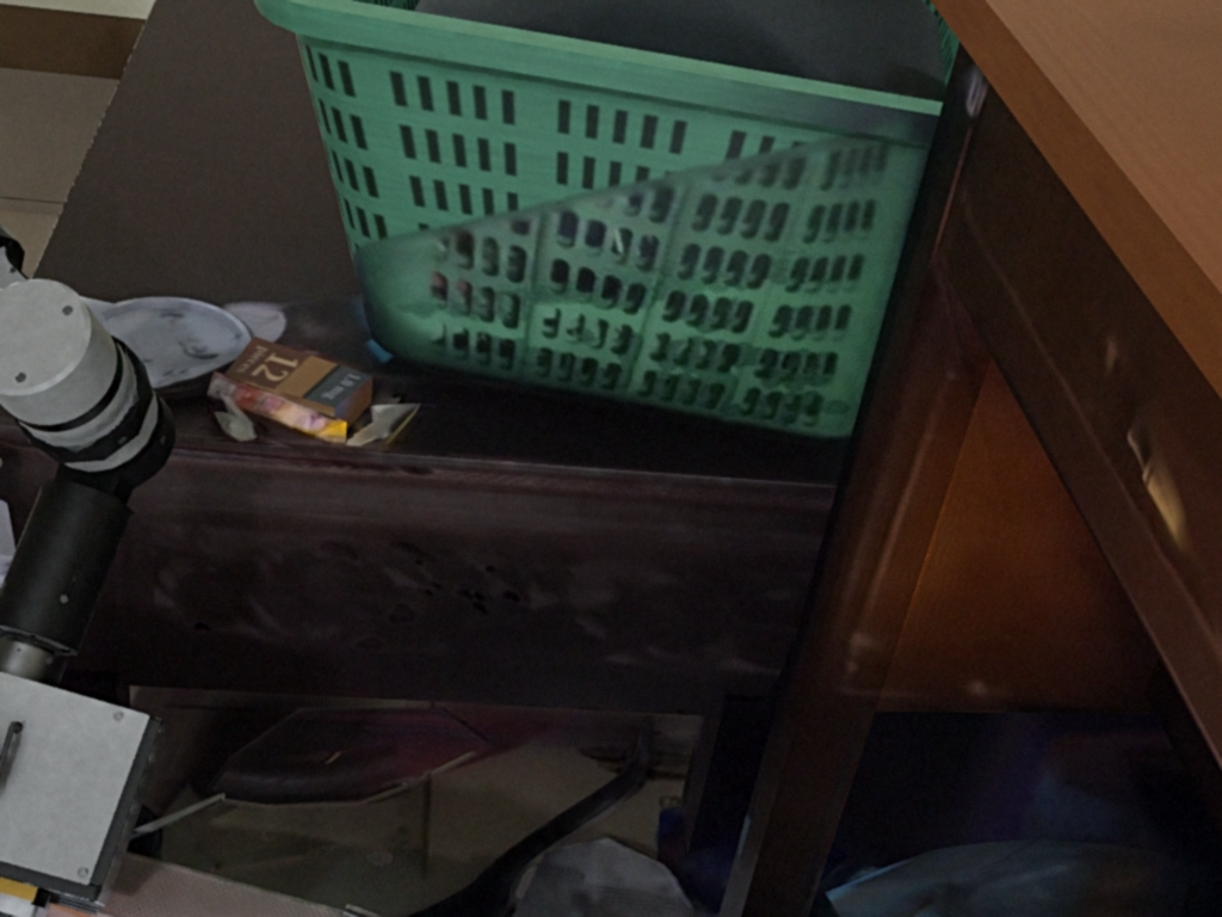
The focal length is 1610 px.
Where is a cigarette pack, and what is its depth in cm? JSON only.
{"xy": [320, 395], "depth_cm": 97.9}
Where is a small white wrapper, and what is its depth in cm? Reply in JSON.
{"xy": [378, 429], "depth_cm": 97.9}
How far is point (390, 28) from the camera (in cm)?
84.2
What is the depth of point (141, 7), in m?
2.23
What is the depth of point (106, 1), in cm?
221.7
